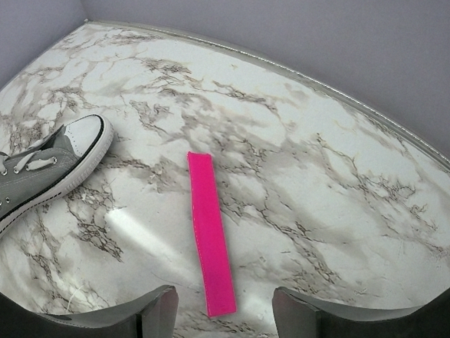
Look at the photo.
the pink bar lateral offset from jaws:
Left 1.0 cm
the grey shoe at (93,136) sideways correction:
Left 14.3 cm
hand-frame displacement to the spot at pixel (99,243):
Left 12.5 cm, then down 6.9 cm, then forward 10.3 cm
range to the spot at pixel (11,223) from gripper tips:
29.2 cm
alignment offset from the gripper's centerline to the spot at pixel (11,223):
Left 26.4 cm, then down 6.1 cm
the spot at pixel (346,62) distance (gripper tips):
34.2 cm
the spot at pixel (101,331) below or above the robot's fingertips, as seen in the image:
Below
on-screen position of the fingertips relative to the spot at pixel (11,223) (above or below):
Below
